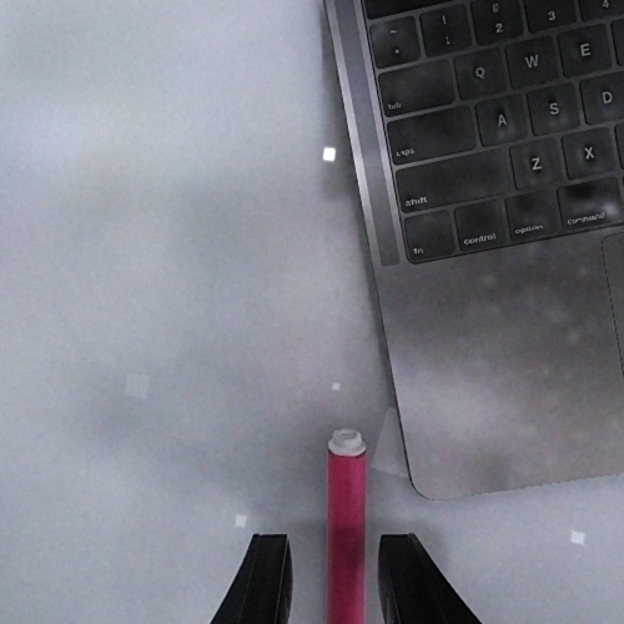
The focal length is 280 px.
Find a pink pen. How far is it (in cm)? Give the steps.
Position in the image: (348, 563)
Edge pixels: (327, 563), (365, 563)
Apparent span = 365 - 327 = 38 px
Physical span ~ 1.4 cm
Distance from the camera = focal length * physical span / apparent span = 280 * 1.4 / 38 = 10.3 cm
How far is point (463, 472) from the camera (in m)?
0.105
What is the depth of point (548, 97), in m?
0.101
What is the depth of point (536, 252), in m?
0.102
